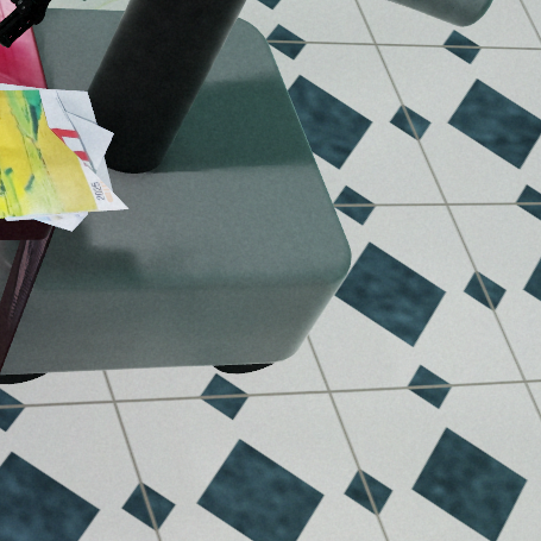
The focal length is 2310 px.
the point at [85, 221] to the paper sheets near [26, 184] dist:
0.40 m
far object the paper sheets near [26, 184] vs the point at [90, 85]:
The point at [90, 85]
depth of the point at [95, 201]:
2.56 m
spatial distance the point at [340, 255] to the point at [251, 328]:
0.15 m
